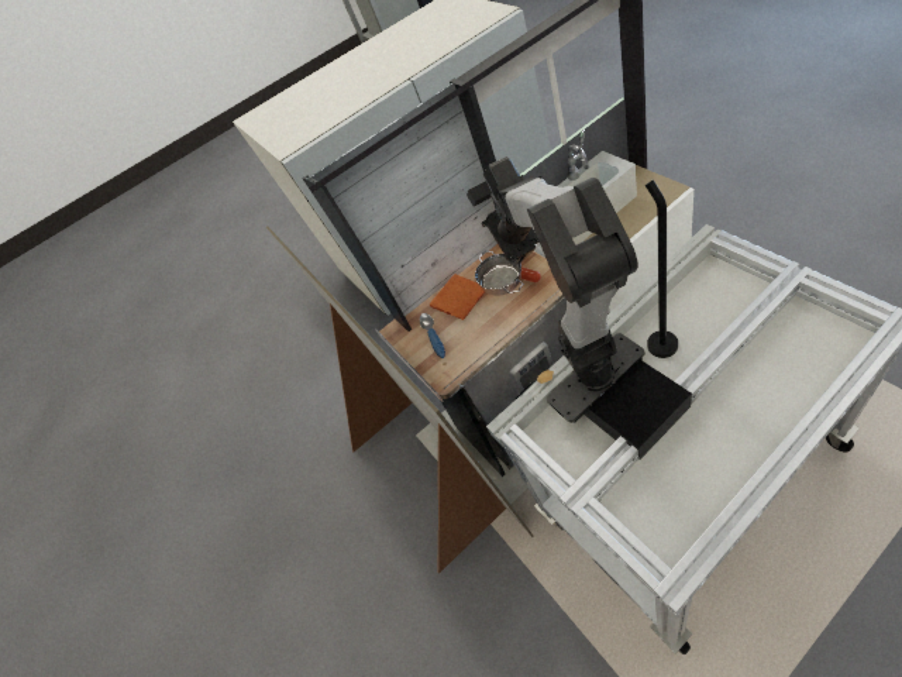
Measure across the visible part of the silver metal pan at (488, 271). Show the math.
Actual span ≈ 9.8 cm
Edge pixels: (474, 273), (521, 273)
Apparent span = 521 - 474 = 47 px
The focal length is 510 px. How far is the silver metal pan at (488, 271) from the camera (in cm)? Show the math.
Depth = focal length * actual span / apparent span = 510 * 9.8 / 47 = 106.3 cm
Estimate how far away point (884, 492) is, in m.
1.187
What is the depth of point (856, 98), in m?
2.019
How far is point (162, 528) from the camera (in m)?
1.601
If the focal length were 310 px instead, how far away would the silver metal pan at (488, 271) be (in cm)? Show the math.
Depth = focal length * actual span / apparent span = 310 * 9.8 / 47 = 64.6 cm
